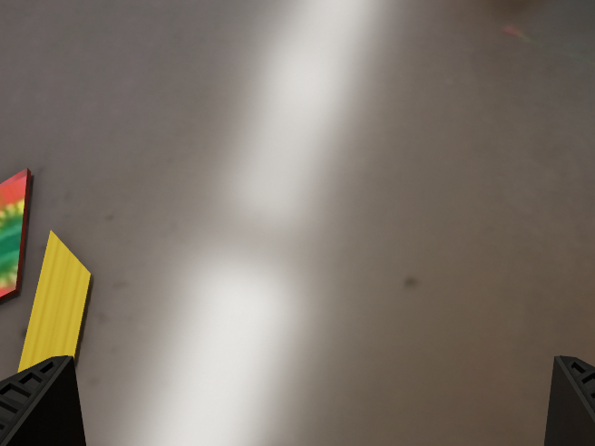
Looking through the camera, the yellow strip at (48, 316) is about 29.2 cm away.
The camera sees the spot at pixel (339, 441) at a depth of 26.8 cm.
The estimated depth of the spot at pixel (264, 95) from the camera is 33.8 cm.
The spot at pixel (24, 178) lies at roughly 31.9 cm from the camera.
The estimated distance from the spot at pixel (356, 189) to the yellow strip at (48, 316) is 14.5 cm.
